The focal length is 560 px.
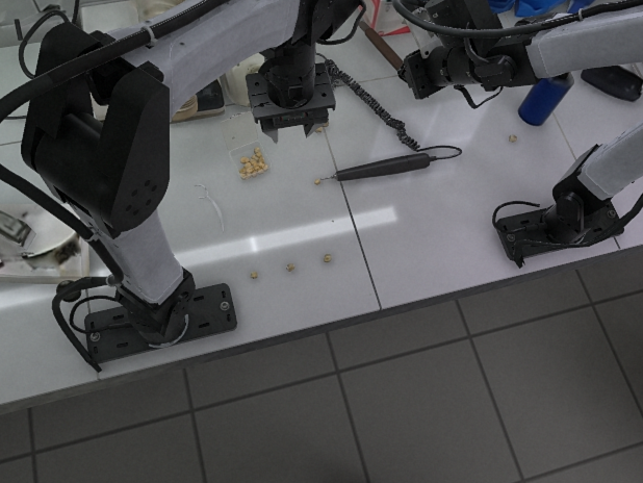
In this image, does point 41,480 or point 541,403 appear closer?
point 41,480

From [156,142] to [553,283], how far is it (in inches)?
60.15

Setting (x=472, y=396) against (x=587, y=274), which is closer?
(x=472, y=396)

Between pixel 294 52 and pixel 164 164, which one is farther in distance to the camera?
pixel 294 52

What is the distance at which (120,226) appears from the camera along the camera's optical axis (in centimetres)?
42.9

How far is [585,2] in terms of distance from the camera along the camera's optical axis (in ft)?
3.522

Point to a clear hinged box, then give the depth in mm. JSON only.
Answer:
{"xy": [241, 138], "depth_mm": 874}

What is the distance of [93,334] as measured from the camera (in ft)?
2.448

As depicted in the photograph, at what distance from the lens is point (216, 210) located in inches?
33.62

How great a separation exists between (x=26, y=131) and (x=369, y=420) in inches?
49.37

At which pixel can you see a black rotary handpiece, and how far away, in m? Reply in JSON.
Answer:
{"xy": [389, 163], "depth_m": 0.881}

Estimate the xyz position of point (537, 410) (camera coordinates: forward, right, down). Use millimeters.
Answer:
(1522, 598, 469)

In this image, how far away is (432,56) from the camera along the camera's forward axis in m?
0.810

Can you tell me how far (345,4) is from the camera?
0.609m

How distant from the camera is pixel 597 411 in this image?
1533 millimetres

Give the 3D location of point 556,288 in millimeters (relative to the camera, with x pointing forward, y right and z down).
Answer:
(1671, 710, 144)

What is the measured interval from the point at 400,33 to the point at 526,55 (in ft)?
1.334

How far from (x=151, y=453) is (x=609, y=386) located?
1270 millimetres

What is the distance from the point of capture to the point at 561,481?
145.2cm
